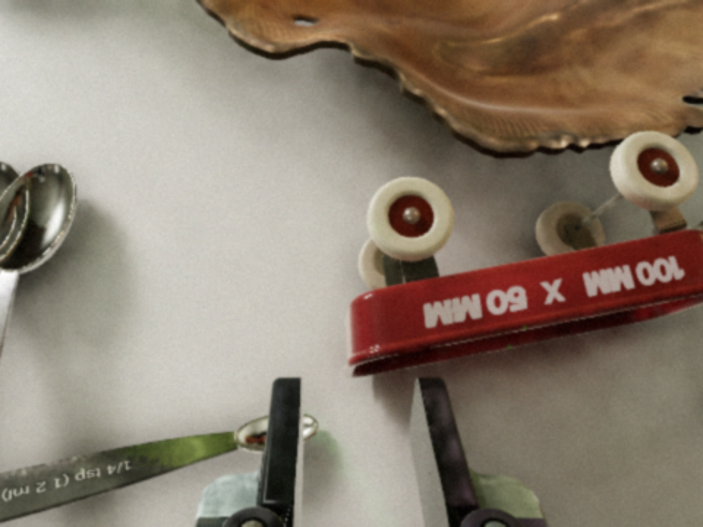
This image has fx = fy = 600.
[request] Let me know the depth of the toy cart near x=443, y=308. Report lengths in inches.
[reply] Maybe 5.6 inches.
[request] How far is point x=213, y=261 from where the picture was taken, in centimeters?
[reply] Estimated at 20.2 centimeters.
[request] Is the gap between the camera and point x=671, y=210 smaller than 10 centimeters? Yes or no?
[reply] No
